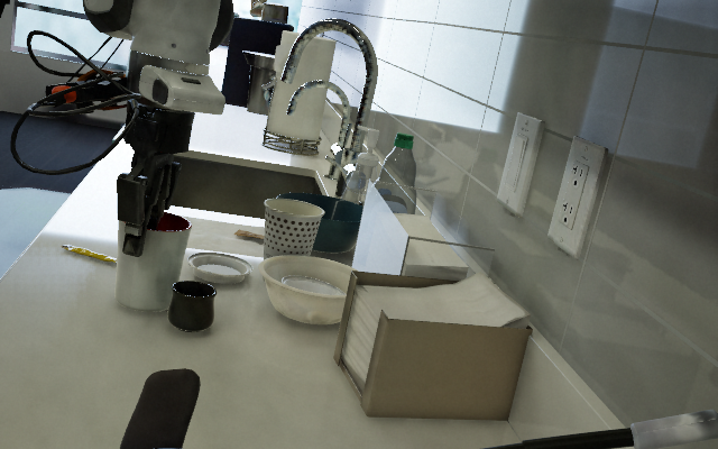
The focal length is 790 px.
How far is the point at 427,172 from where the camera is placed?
4.551 feet

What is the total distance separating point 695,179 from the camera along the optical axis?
62.2 centimetres

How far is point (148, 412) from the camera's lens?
1.467ft

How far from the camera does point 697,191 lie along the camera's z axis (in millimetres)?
617

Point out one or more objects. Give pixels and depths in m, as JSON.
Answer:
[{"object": "napkin holder", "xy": [415, 359], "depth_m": 0.813}, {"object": "patterned paper cup", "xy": [290, 216], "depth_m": 1.104}, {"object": "small chrome faucet", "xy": [295, 98], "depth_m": 1.904}]

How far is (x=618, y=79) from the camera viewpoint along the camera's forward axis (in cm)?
76.6

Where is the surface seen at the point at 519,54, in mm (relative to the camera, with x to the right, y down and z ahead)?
(210, -222, 1034)

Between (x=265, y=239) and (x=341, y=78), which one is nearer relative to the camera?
(x=265, y=239)

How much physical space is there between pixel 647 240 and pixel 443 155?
0.654 metres

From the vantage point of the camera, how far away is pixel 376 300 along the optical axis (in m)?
0.880

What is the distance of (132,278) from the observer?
37.41 inches

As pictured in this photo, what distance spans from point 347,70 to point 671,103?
6.133 feet

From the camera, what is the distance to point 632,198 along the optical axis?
2.329ft

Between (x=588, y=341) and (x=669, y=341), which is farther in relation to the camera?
(x=588, y=341)

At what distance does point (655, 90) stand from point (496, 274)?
36.6 cm

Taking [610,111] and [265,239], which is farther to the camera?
[265,239]

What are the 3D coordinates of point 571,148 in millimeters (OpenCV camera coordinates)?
(222, -79, 828)

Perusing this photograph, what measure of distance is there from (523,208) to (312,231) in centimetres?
32.1
